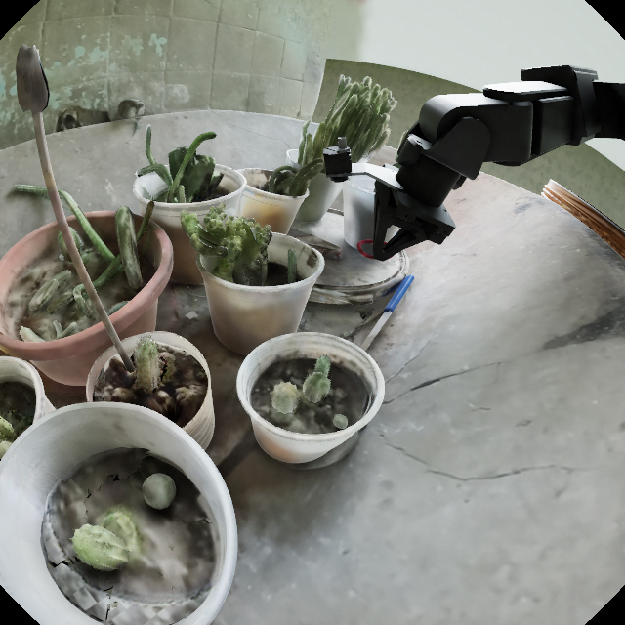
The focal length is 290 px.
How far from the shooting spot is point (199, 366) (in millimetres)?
183

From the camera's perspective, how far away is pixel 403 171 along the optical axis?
0.25 meters

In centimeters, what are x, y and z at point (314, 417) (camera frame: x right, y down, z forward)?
(0.2, 7.0, 18.3)

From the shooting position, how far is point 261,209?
34.6 cm

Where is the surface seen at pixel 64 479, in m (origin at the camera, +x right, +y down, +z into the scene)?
(-0.126, 0.084, 0.088)

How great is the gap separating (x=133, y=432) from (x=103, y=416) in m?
0.02

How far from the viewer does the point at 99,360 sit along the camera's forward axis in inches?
5.96

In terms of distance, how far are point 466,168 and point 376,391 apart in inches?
8.05

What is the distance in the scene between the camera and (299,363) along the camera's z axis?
0.726 feet

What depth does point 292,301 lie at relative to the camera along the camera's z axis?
23.2 centimetres

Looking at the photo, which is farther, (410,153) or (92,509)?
(410,153)

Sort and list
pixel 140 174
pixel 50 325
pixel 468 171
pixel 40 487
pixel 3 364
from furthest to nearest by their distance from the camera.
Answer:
pixel 140 174, pixel 468 171, pixel 50 325, pixel 3 364, pixel 40 487

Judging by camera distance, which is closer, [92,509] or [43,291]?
[92,509]

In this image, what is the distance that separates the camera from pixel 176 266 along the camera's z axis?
11.75 inches

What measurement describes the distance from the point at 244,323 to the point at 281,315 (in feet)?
0.10

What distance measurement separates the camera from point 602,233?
261 mm

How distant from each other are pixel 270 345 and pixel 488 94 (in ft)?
0.96
